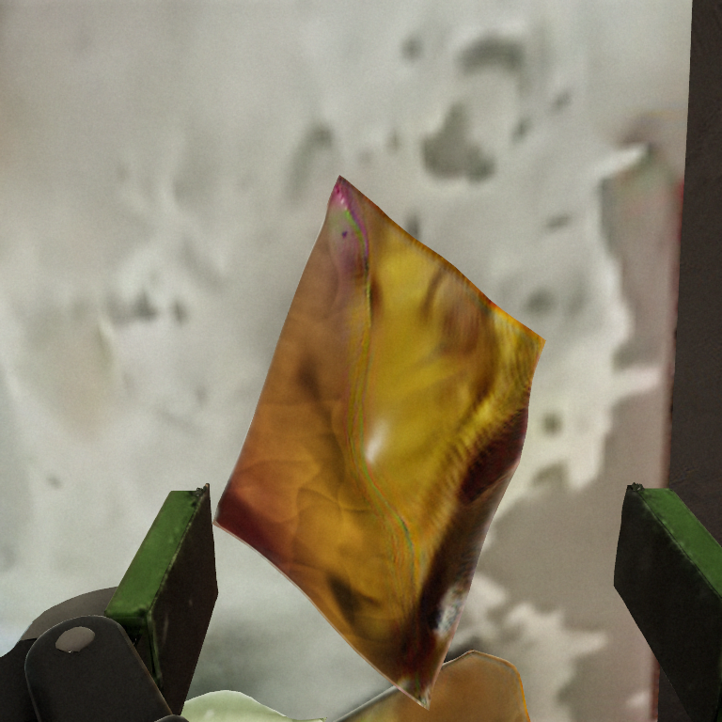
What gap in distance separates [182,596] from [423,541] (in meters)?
0.07

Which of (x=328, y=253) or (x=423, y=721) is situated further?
(x=423, y=721)

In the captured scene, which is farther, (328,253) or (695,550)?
(328,253)

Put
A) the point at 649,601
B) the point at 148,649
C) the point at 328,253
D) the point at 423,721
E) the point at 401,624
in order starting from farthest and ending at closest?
the point at 423,721 → the point at 401,624 → the point at 328,253 → the point at 649,601 → the point at 148,649

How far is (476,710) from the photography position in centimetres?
23.0

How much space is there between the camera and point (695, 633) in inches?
3.94

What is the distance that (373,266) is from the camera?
0.15m

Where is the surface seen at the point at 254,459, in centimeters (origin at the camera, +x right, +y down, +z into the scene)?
(-2.7, 2.5, 16.7)

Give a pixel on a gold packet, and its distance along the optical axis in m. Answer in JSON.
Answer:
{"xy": [395, 487], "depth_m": 0.154}

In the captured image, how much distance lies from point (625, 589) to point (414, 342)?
6.5 centimetres

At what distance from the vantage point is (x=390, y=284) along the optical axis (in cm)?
14.8

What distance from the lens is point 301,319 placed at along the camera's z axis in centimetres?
15.5

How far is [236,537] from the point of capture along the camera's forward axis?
0.18 m

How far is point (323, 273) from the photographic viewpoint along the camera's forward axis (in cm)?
15.2

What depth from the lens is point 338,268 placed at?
0.15 meters

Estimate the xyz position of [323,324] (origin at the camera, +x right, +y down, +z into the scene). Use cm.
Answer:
(-0.9, -0.8, 15.3)
